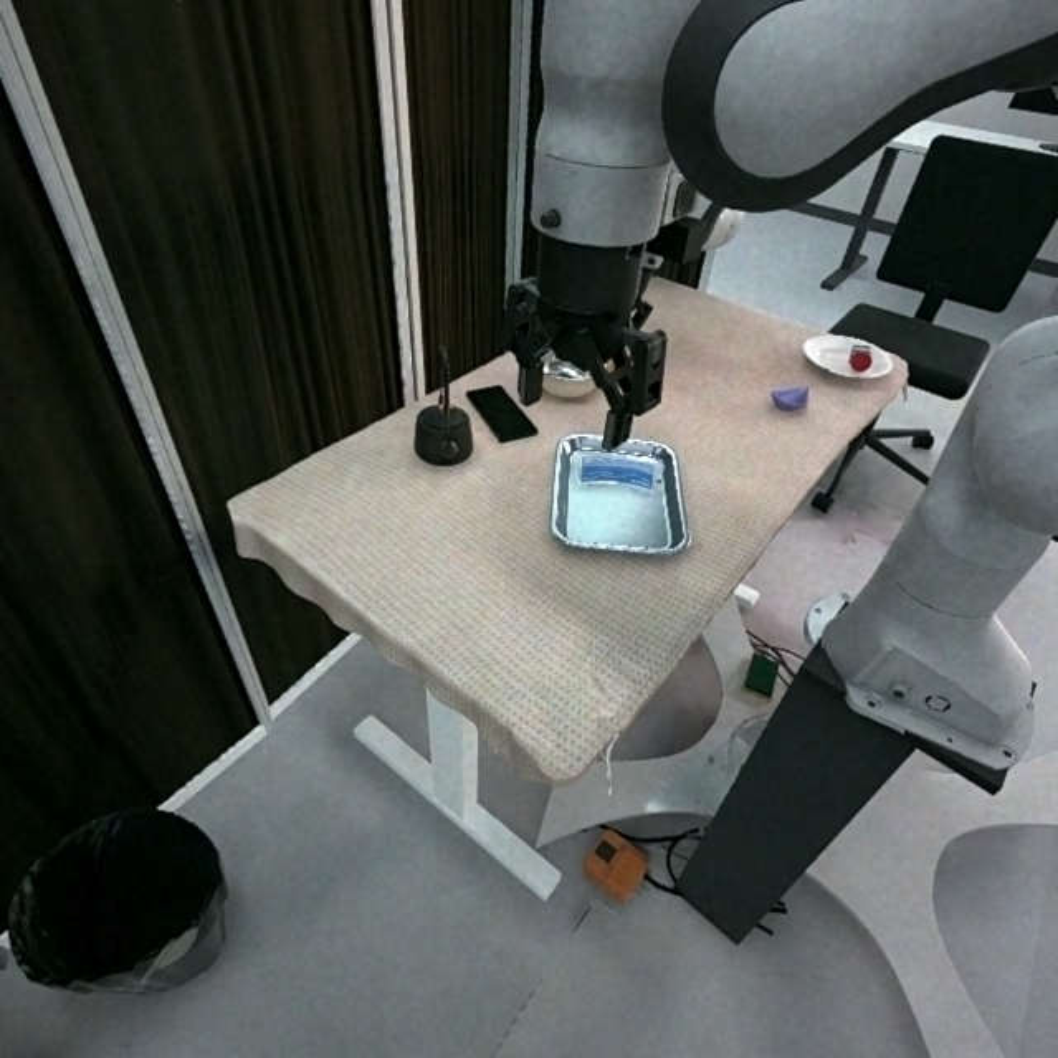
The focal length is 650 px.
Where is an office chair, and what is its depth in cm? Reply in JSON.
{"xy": [949, 248], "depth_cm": 200.8}
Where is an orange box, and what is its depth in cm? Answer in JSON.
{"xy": [625, 867], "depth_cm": 122.1}
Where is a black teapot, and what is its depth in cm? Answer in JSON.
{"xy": [455, 445], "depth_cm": 96.6}
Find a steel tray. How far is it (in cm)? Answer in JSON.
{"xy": [590, 513], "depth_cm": 93.0}
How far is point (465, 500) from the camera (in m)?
0.94
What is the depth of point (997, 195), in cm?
187.6
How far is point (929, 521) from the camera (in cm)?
60.8
